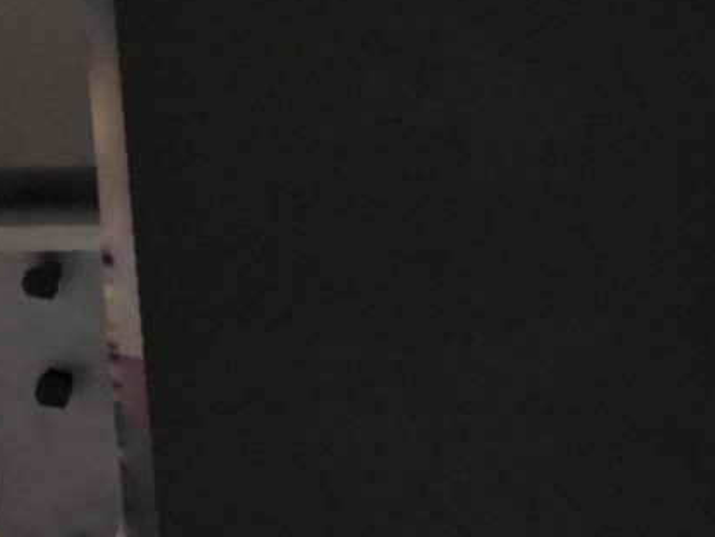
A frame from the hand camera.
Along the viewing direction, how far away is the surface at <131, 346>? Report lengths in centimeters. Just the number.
8.7
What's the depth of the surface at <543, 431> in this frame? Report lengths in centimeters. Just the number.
8.8
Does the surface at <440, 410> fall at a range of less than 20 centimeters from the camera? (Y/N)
Y
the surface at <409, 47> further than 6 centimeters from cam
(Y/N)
Y
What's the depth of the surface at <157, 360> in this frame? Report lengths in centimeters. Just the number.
8.7
